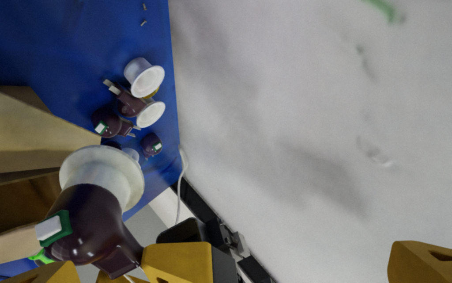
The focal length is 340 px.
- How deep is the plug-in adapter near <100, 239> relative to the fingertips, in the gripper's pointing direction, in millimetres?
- 49 mm
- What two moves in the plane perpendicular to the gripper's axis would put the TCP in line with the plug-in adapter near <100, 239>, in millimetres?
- left 58 mm, down 38 mm
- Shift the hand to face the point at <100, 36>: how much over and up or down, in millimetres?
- left 121 mm, up 7 mm
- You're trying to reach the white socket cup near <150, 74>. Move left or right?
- left
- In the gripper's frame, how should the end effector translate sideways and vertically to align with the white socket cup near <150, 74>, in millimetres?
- left 88 mm, down 52 mm
